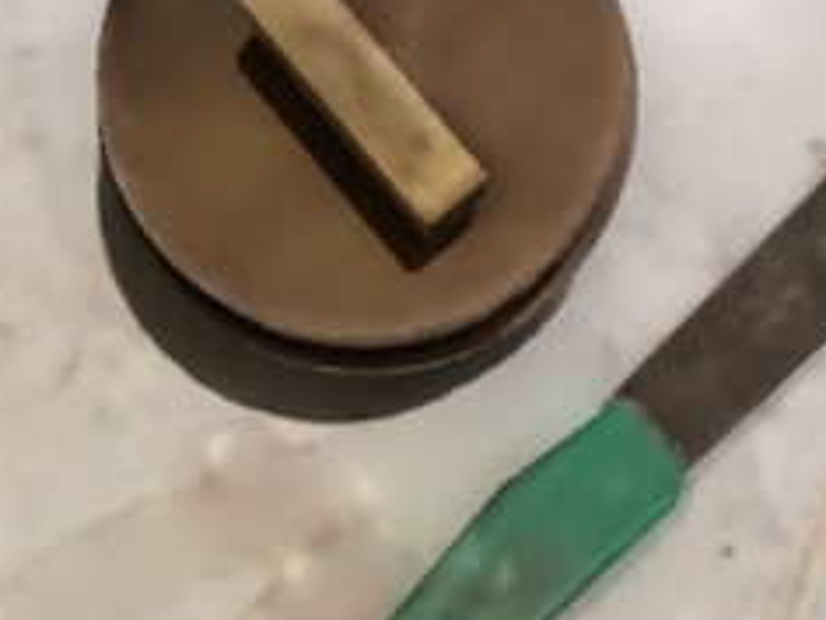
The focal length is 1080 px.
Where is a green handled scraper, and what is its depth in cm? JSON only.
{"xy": [498, 583], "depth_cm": 23.4}
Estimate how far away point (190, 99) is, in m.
0.22
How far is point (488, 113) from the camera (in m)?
0.22
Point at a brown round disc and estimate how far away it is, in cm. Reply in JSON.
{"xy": [355, 211], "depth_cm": 21.6}
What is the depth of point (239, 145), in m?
0.22
